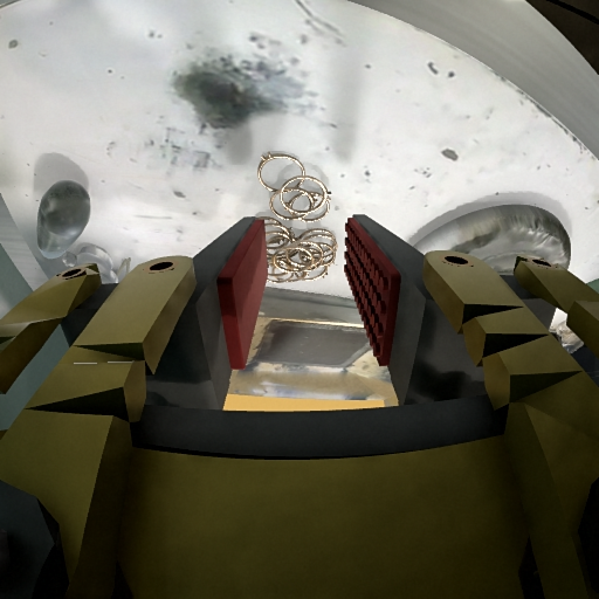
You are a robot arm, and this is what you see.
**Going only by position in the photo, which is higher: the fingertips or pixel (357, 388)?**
In the photo, the fingertips appear higher than pixel (357, 388).

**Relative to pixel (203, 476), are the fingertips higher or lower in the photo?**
In the photo, the fingertips appear higher than pixel (203, 476).

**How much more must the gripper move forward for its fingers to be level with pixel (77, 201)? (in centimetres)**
0.6 centimetres in the pointing direction.

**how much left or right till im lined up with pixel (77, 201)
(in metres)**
From here, 0.096 metres to the left.

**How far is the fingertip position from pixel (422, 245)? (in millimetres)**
I estimate 74 millimetres.

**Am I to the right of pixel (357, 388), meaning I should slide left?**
No

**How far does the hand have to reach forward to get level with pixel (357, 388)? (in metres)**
0.267 metres in the pointing direction.

